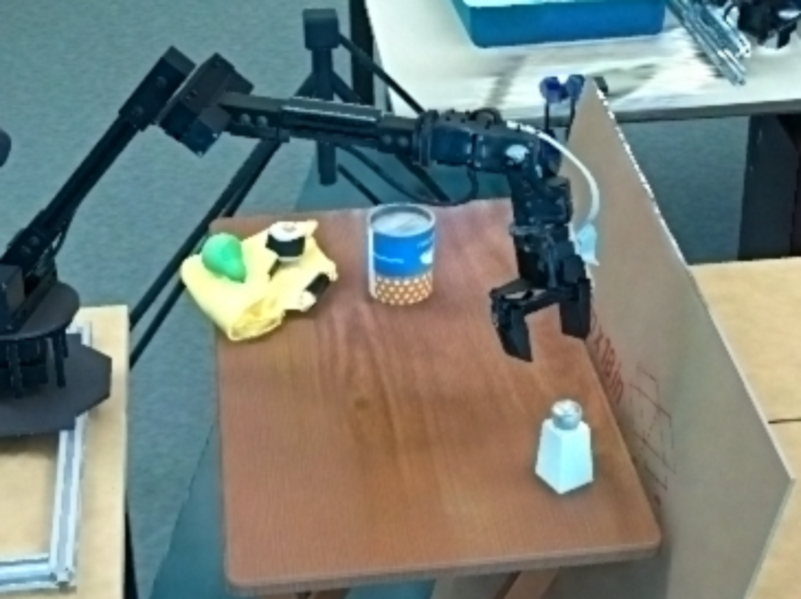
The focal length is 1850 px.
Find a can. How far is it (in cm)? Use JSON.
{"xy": [391, 264], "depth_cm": 177.6}
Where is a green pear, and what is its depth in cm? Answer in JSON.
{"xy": [220, 260], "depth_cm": 178.7}
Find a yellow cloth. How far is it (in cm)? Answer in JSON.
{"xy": [242, 306], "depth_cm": 174.1}
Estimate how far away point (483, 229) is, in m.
1.935
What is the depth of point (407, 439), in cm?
160.7
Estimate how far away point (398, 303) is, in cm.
179.8
